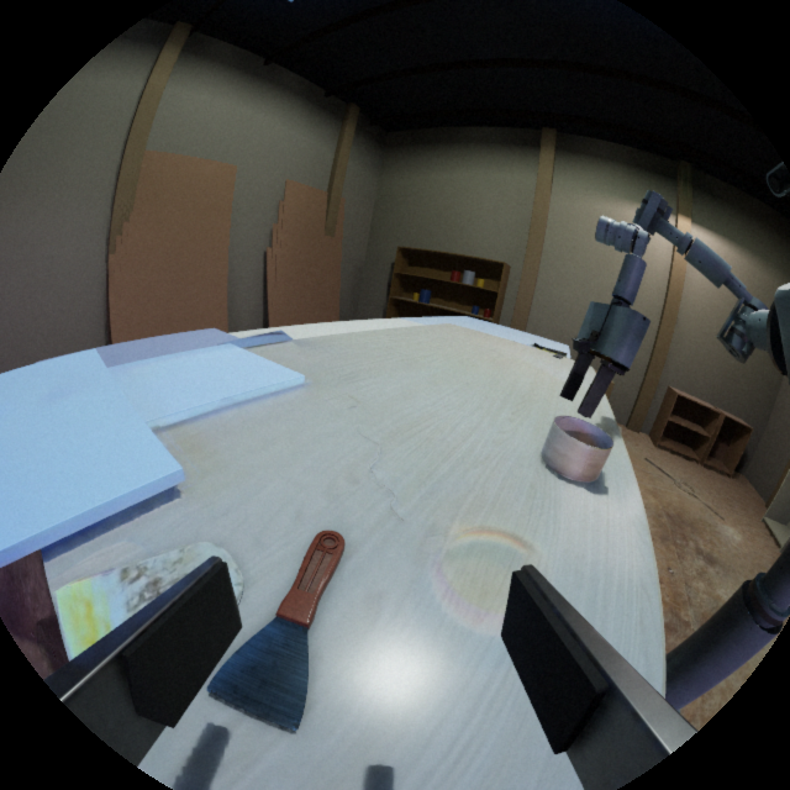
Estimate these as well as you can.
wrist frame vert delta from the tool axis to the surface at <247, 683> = 0.11 m down.
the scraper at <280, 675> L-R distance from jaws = 0.06 m to the left.
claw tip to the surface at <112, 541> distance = 0.27 m.
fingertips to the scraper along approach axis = 0.05 m.
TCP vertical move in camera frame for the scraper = Down.
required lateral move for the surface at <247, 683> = Left.
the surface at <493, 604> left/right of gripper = Right.
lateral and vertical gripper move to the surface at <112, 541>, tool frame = 0.25 m to the left, 0.06 m down.
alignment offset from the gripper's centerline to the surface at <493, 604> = 0.09 m to the right, 0.11 m down.
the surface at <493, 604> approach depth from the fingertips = 0.14 m.
